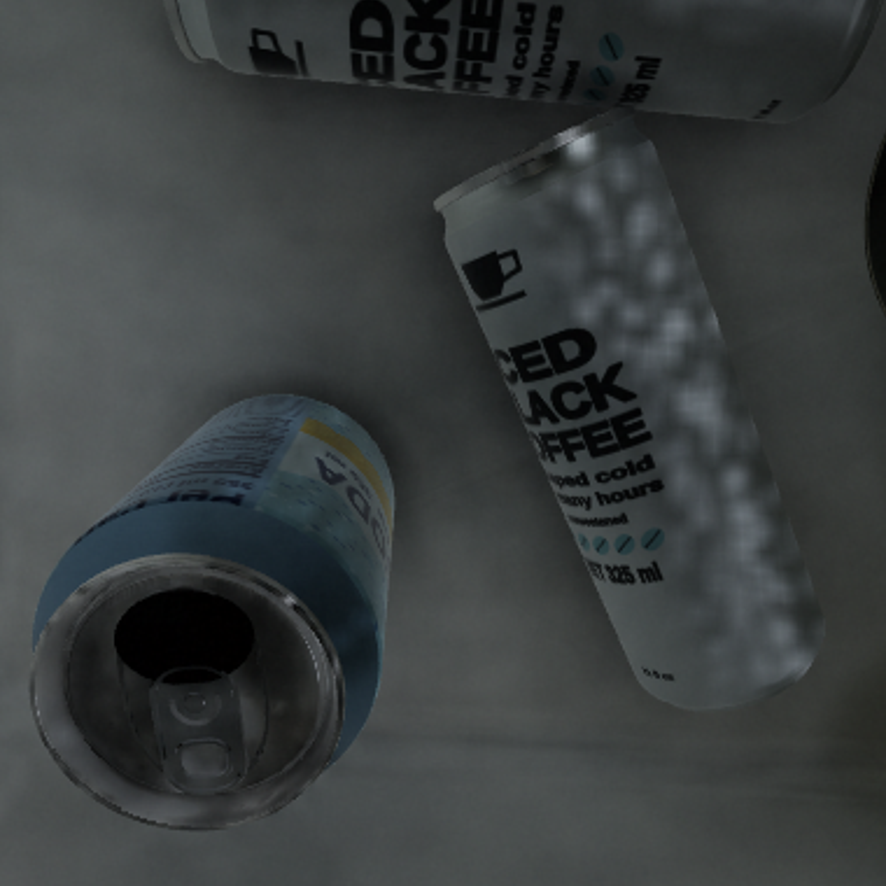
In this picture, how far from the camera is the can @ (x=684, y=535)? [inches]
8.1 inches
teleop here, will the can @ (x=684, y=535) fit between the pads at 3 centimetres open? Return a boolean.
False
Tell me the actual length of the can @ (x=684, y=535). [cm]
15.1 centimetres
